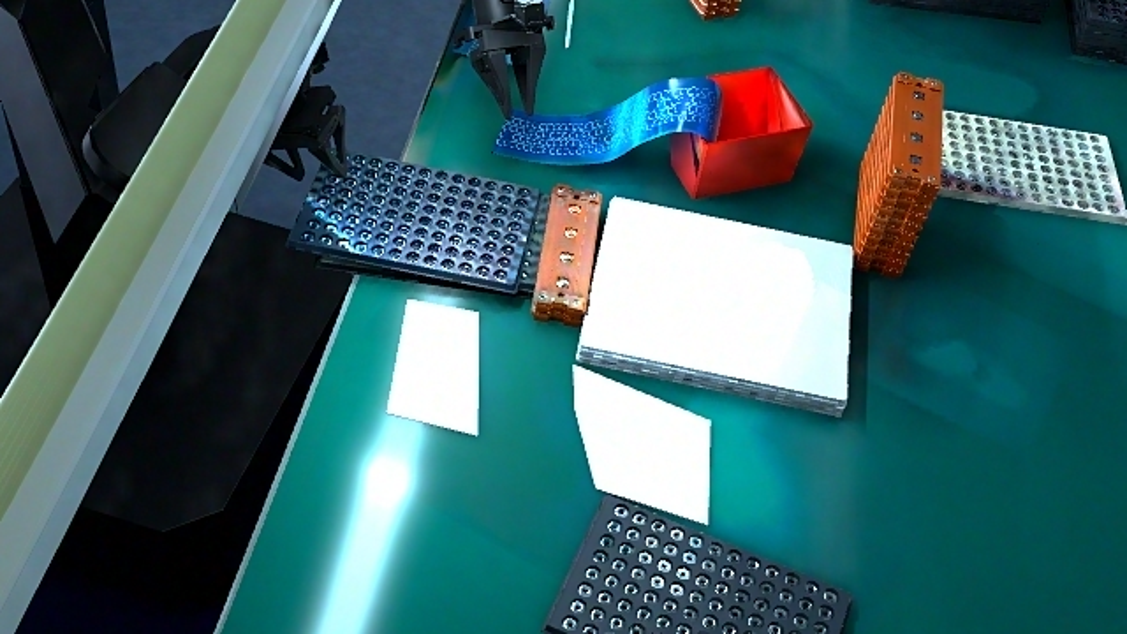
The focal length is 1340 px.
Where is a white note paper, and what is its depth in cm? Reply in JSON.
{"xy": [432, 393], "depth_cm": 140.5}
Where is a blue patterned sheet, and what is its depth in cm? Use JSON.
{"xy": [617, 122], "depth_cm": 167.1}
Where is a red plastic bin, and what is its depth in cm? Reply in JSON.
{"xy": [749, 115], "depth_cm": 170.8}
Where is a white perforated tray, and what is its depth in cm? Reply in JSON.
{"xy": [1020, 161], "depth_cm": 176.2}
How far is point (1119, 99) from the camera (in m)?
1.896
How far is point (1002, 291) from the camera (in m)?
1.611
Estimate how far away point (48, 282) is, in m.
1.898
